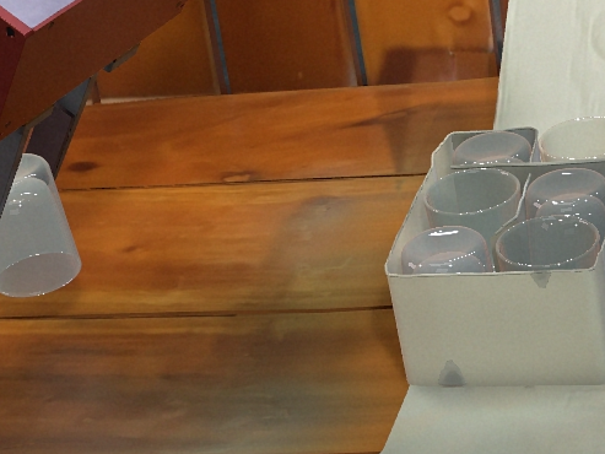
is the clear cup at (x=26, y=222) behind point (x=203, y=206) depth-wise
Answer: no
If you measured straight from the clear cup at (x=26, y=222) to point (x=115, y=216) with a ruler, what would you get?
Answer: 0.165 m
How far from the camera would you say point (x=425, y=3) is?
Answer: 1.241 m
